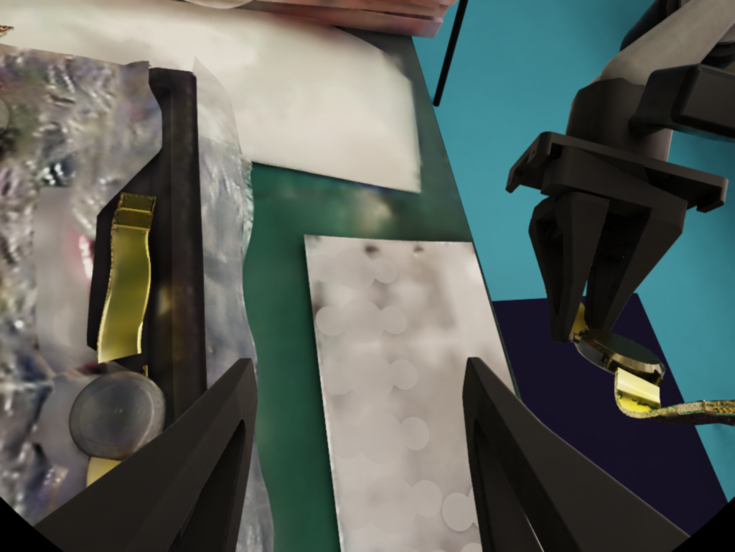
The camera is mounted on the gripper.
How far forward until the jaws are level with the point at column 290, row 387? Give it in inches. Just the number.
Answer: 6.9
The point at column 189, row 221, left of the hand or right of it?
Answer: left
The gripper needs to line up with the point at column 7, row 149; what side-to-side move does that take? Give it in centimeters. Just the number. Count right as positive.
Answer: -17.8
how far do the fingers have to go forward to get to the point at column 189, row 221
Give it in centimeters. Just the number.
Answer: 14.8
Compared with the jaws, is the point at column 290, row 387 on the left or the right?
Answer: left
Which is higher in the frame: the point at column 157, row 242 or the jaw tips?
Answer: the point at column 157, row 242
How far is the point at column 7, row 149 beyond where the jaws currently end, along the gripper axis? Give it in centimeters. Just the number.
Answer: 16.0
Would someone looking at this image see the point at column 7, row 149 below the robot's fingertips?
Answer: no
